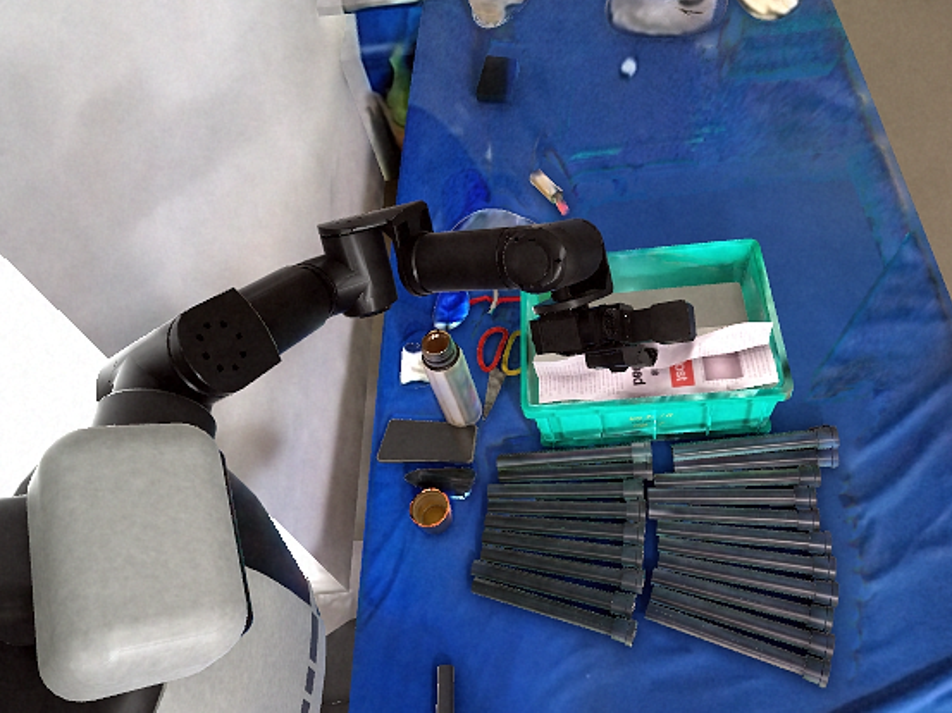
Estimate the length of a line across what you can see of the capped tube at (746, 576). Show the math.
True span: about 21.5 cm
Opposite edges: (659, 559), (813, 590)
Apparent span = sqrt((813 - 659)^2 + (590 - 559)^2) = 157 px
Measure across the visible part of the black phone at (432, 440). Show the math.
True span: about 16.3 cm
Opposite edges: (382, 440), (474, 440)
Apparent span = 474 - 382 = 92 px
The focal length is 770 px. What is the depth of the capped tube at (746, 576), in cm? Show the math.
Depth = focal length * true span / apparent span = 770 * 21.5 / 157 = 105.4 cm
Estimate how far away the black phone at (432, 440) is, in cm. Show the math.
Depth = focal length * true span / apparent span = 770 * 16.3 / 92 = 136.4 cm
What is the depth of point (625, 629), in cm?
107.3
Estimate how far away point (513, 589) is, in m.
1.138
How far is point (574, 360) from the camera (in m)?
1.150
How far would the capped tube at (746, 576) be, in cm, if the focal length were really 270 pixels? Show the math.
Depth = focal length * true span / apparent span = 270 * 21.5 / 157 = 37.0 cm
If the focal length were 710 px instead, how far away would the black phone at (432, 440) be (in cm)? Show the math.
Depth = focal length * true span / apparent span = 710 * 16.3 / 92 = 125.8 cm
